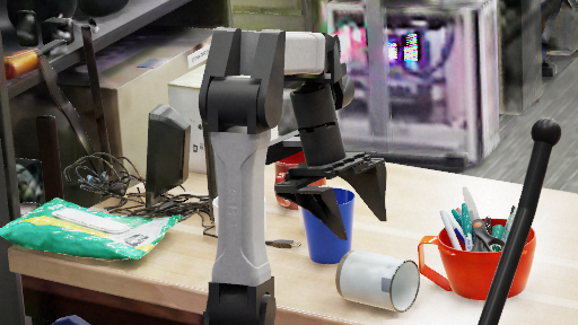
What's farther from the viewpoint: the black speaker located at 175,158 or point 501,281?

The black speaker located at 175,158.

In terms of distance from the camera, does the cylinder located at 364,279 exceed point 120,49?

No.

Of point 120,51 and the green packet located at 95,227, which lies nearer to the camera?

The green packet located at 95,227.

Depth estimate for the scissors located at 481,236, please. (Unit: centimetres)

Approximately 277 cm.

